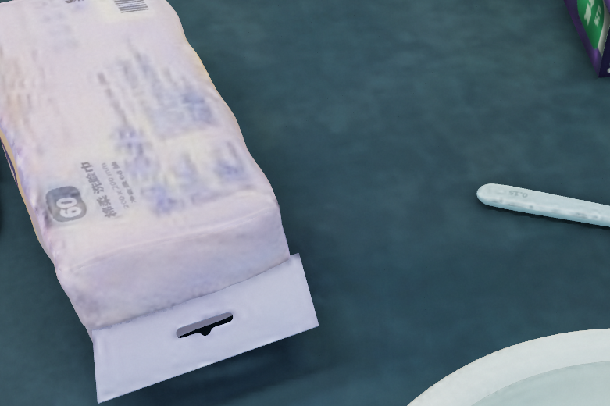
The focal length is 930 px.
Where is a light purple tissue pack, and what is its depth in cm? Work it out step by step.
Location: (117, 191)
Edges: (27, 210), (241, 131)
Span in pixels = √((241 − 27)² + (210 − 131)²) = 228 px
Physical span ≈ 11.1 cm
Depth = focal length × physical span ÷ span in pixels = 930 × 11.1 ÷ 228 = 45.3 cm
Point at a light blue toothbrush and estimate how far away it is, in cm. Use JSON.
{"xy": [555, 208], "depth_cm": 52.2}
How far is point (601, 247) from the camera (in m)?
0.516
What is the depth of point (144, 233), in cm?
42.8
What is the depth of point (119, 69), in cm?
49.3
